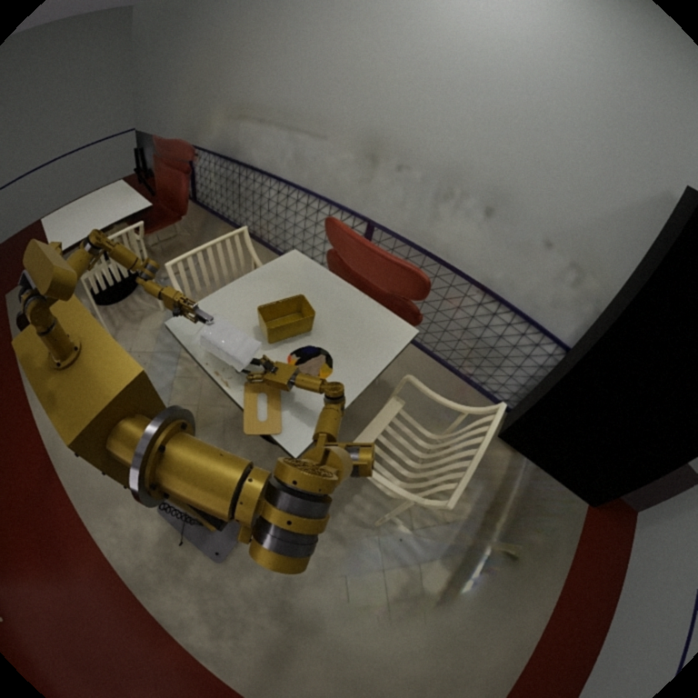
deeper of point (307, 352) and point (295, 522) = Point (307, 352)
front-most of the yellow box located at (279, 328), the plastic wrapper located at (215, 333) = The plastic wrapper
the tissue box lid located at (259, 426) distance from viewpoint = 100 centimeters
